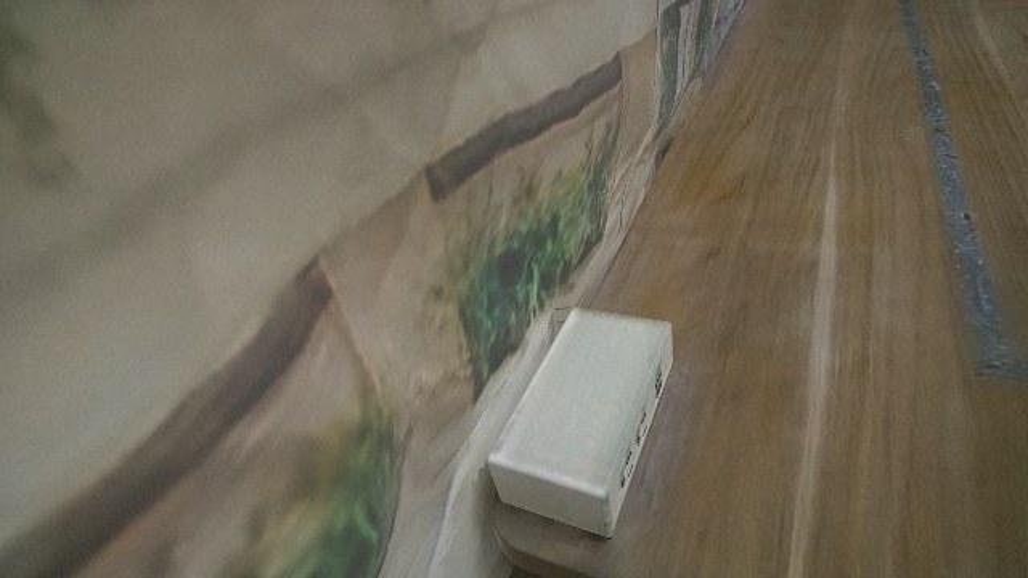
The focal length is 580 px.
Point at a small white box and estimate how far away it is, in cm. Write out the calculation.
Pixel: (603, 360)
Opposite edges: (543, 515), (615, 313)
Apparent span = sqrt((615 - 543)^2 + (515 - 313)^2) = 214 px
Physical span ≈ 14.1 cm
Distance from the camera = focal length * physical span / apparent span = 580 * 14.1 / 214 = 38.2 cm
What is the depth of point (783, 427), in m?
0.363
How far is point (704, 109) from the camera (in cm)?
74.9
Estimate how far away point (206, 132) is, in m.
0.142
